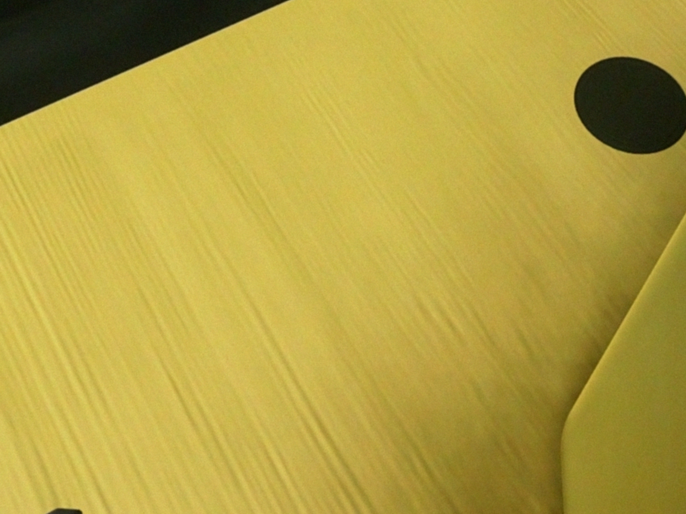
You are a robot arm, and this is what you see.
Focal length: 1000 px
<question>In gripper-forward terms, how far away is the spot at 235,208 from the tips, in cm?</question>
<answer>approximately 34.6 cm</answer>
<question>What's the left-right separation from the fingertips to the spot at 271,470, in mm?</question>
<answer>left: 36 mm</answer>
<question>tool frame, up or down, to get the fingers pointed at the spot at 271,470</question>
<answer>down</answer>
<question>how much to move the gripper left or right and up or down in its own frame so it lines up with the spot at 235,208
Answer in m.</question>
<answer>left: 0.059 m, down: 0.110 m</answer>
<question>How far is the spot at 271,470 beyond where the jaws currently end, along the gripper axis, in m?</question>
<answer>approximately 0.255 m</answer>
